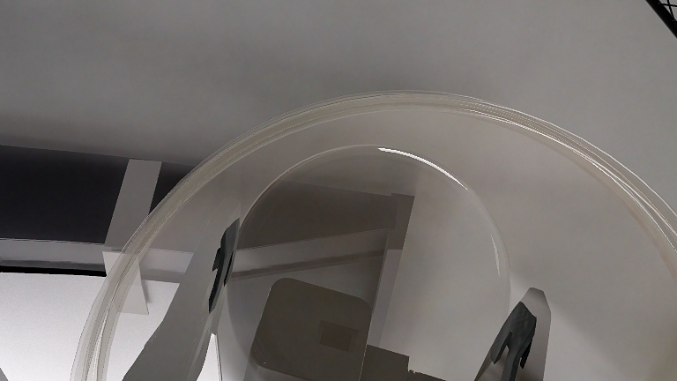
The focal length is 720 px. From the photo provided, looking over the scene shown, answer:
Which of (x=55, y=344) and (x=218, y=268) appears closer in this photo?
(x=218, y=268)

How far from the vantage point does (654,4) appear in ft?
1.125

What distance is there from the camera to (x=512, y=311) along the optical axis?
0.193 metres

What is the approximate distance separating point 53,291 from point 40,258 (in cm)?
3.5

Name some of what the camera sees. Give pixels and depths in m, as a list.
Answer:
- black wire rack (670, 24): 0.335 m

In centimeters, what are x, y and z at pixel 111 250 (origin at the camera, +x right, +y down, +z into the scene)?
(-16.2, 4.2, 51.1)

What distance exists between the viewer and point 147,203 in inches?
20.84

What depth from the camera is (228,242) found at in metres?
0.178

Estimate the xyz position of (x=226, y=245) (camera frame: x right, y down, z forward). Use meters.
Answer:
(-0.028, 0.014, 0.176)

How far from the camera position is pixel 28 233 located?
50.6 centimetres

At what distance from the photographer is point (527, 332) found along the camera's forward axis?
0.175 metres

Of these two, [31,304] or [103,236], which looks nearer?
[103,236]

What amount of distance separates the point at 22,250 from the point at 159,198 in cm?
10.3

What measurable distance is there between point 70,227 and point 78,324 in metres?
0.108

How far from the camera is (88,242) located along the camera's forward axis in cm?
50.6

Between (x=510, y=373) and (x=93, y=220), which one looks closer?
(x=510, y=373)

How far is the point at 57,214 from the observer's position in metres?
0.518

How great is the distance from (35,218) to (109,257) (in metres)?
0.064
